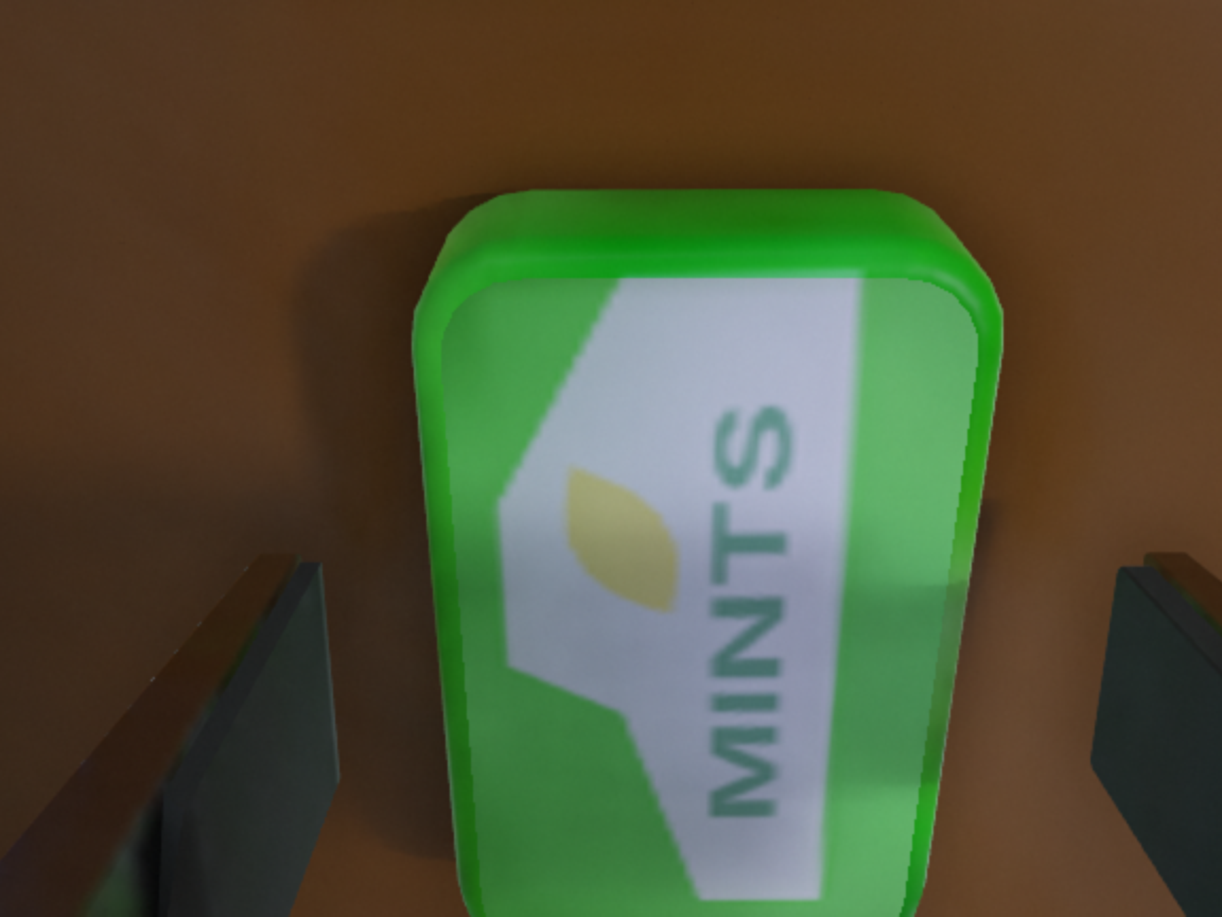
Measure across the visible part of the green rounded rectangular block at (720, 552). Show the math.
Actual size ≈ 5.1 cm
Edges: (428, 552), (973, 552)
Size in pixels = 973 − 428 = 545 px
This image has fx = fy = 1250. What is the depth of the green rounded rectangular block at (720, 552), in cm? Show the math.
Depth = focal length × actual size ÷ size in pixels = 1250 × 5.1 ÷ 545 = 11.7 cm
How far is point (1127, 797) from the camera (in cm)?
11.8
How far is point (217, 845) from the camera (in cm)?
8.8
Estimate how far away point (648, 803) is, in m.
0.132
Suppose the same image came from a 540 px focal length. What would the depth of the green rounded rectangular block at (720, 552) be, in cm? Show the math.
Depth = focal length × actual size ÷ size in pixels = 540 × 5.1 ÷ 545 = 5.1 cm
